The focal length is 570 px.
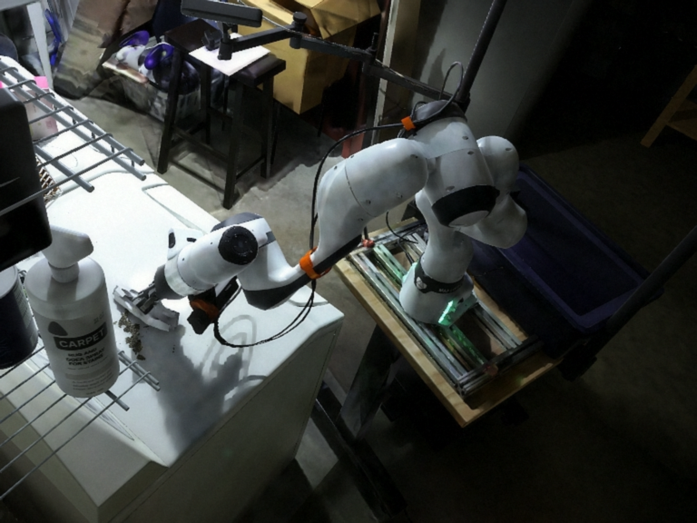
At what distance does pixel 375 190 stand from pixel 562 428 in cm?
184.5

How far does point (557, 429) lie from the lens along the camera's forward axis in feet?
7.607

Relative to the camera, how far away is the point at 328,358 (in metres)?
1.520

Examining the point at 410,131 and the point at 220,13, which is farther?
the point at 220,13

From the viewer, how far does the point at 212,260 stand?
3.081 ft

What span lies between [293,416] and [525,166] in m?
1.063

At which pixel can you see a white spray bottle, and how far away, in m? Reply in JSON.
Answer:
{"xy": [58, 307], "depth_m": 0.574}

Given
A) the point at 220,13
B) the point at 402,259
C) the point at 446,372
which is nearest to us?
the point at 220,13

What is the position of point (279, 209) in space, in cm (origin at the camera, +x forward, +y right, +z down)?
(282.8, -34.5, -26.0)

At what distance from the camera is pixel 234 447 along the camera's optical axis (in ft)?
4.112

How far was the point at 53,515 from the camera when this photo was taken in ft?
3.917

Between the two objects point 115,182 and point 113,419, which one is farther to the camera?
point 115,182

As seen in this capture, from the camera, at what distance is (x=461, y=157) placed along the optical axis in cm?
90.8

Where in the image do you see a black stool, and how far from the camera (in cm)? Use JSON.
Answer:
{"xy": [191, 41], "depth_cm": 240.0}

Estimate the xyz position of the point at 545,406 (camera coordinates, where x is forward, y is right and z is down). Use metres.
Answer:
(2.385, 0.828, 0.607)

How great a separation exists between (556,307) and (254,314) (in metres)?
0.746

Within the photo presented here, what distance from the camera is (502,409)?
7.182 ft

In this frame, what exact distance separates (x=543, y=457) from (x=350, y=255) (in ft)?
4.125

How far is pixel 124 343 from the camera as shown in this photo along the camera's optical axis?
1.128m
